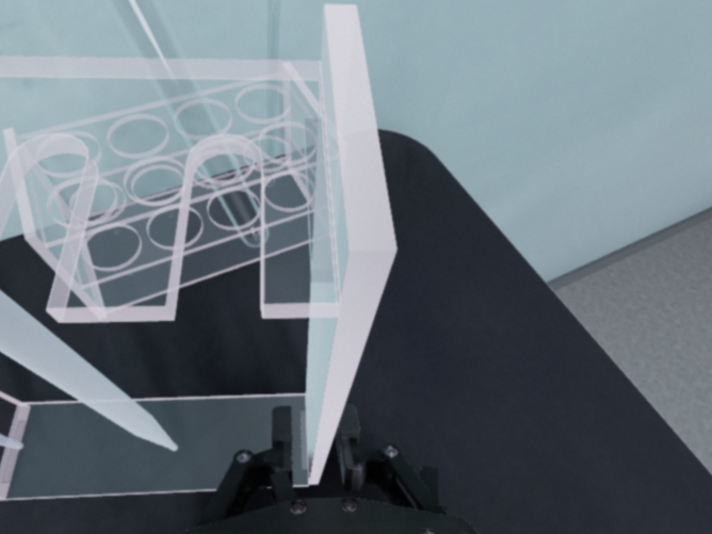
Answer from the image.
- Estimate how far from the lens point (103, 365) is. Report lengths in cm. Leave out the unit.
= 21.1
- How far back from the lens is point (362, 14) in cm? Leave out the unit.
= 27.8
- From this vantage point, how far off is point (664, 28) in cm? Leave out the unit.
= 47.0
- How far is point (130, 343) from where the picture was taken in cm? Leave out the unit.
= 22.1
